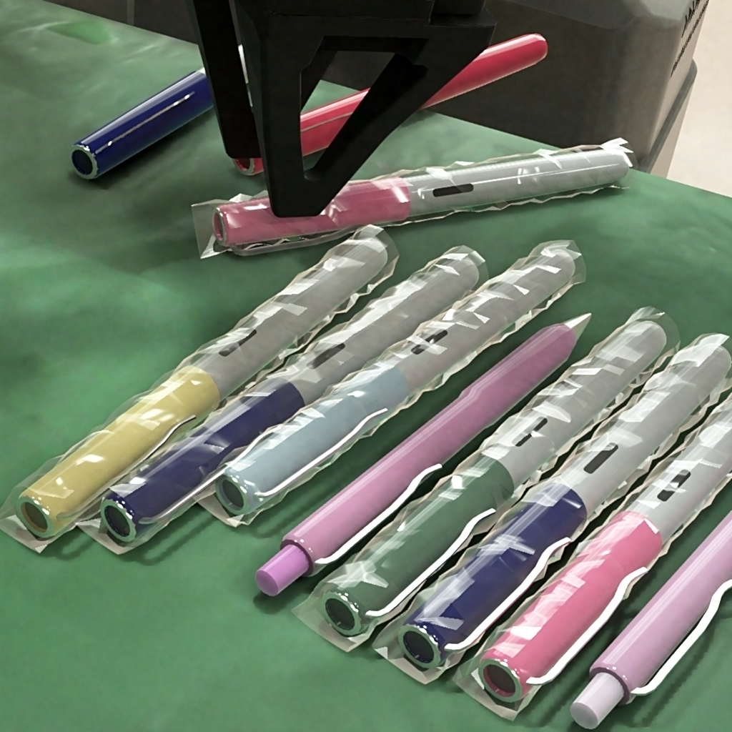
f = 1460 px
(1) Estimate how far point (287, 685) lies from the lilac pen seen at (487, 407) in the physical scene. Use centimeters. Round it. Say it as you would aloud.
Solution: ten centimetres
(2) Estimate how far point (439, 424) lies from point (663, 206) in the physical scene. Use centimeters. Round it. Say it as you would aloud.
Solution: fifteen centimetres
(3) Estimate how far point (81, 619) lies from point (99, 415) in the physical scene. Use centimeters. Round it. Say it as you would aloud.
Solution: six centimetres
